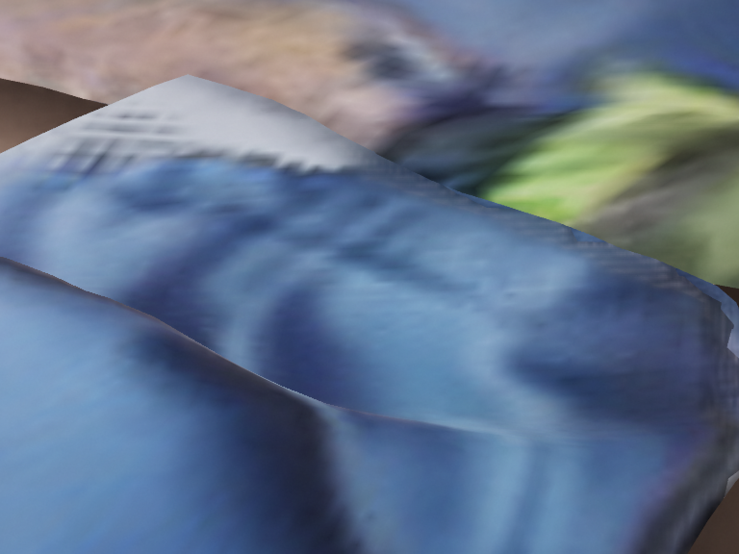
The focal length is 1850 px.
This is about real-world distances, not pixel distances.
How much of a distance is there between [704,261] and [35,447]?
0.136 metres

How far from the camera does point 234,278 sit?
0.991 feet

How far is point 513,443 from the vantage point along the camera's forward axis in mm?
254

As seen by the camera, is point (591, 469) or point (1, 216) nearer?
point (591, 469)

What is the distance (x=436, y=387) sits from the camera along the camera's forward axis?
0.279 metres

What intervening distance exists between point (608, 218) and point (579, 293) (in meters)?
0.031

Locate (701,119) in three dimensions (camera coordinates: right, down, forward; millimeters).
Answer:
(54, -26, 304)

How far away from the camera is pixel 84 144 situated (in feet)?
1.088

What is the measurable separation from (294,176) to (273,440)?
9.8cm

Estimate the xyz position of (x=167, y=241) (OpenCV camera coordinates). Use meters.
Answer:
(-0.034, -0.006, 0.312)

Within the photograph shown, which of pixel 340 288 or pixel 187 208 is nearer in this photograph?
pixel 340 288

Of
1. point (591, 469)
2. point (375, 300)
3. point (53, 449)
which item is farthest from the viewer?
point (375, 300)

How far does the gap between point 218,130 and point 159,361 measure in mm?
100

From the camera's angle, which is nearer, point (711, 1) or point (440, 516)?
point (440, 516)

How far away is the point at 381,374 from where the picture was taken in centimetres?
28.1

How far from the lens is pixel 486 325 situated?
291mm

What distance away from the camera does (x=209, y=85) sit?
0.345 meters

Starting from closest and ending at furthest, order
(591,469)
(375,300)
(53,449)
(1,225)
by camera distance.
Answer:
(53,449) < (591,469) < (375,300) < (1,225)

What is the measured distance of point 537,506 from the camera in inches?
9.68

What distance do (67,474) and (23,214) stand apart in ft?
0.332

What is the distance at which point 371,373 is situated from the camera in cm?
28.1

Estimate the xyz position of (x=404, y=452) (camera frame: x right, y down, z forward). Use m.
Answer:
(0.005, 0.023, 0.243)
